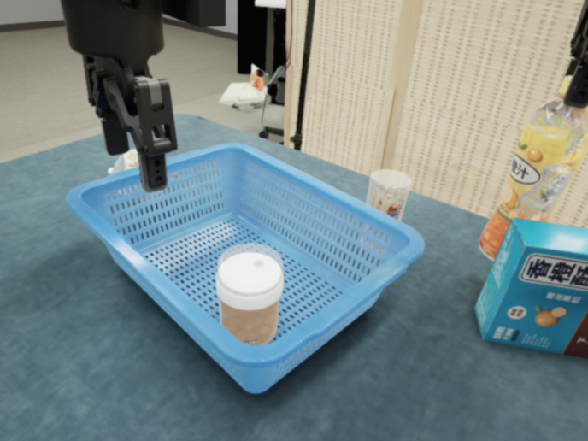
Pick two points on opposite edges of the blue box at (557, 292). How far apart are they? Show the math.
True span ≈ 14.6 cm
Edges: (548, 351), (568, 225)
Apparent span = sqrt((568 - 548)^2 + (351 - 225)^2) = 128 px
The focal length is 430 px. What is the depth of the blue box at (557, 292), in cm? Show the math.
Distance = focal length * true span / apparent span = 430 * 14.6 / 128 = 49.0 cm
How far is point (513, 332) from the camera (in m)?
0.486
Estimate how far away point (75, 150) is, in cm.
83.0
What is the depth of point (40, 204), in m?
0.664
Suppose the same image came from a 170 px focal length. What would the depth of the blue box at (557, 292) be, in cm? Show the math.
Distance = focal length * true span / apparent span = 170 * 14.6 / 128 = 19.4 cm
